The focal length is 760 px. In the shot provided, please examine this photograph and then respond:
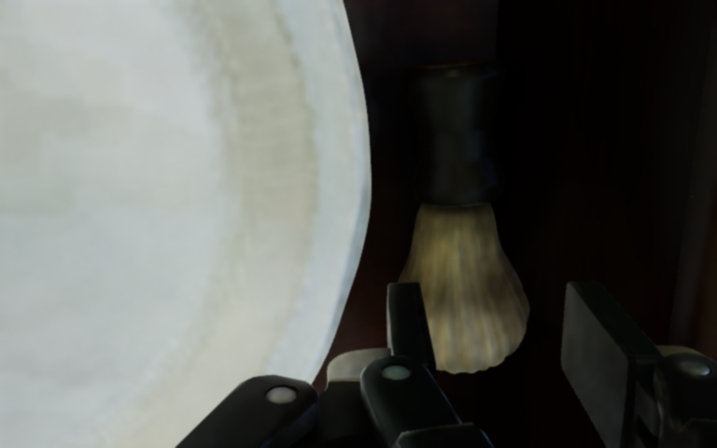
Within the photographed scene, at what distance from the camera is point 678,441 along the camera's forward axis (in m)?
0.106

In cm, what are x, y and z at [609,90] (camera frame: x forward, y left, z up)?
(23.9, -7.9, 4.2)

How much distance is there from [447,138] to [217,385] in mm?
109

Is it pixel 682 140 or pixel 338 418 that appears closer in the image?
pixel 338 418

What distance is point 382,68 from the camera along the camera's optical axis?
10.56 inches

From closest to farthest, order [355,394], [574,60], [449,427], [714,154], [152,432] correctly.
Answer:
[449,427], [355,394], [714,154], [152,432], [574,60]

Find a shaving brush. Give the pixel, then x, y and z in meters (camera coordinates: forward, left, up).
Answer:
(459, 279), at (0.259, -0.034, -0.019)

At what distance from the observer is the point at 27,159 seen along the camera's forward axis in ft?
0.653

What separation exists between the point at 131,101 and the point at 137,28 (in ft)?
0.063

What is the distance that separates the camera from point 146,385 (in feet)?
0.755

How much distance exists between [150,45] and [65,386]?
101mm

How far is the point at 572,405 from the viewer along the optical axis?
276 mm

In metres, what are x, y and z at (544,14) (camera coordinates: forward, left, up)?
(0.261, -0.064, 0.072)

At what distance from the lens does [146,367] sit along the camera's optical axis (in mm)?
229

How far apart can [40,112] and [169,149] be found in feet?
0.113

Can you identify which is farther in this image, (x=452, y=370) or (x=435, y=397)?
(x=452, y=370)

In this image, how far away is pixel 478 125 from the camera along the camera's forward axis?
0.830 ft

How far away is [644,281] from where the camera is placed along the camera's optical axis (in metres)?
0.237
